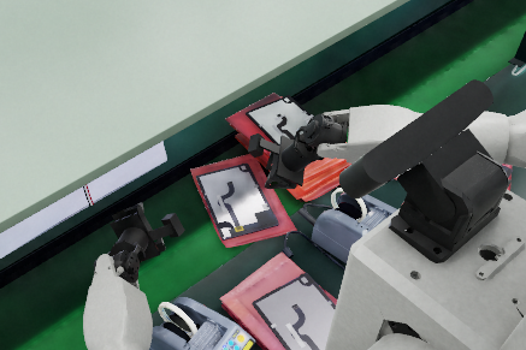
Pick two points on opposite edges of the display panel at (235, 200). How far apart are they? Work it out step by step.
Actual span ≈ 15.2 cm
Opposite edges: (210, 211), (262, 190)
Apparent span = √((262 − 210)² + (211 − 190)²) = 56 px
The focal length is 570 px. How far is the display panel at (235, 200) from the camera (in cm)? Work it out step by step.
Depth = focal length × actual span / apparent span = 570 × 15.2 / 56 = 154.7 cm
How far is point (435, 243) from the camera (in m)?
0.544
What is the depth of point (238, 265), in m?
1.382
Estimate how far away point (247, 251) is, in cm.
140.6
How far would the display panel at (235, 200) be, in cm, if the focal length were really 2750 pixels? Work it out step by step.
Depth = focal length × actual span / apparent span = 2750 × 15.2 / 56 = 746.4 cm
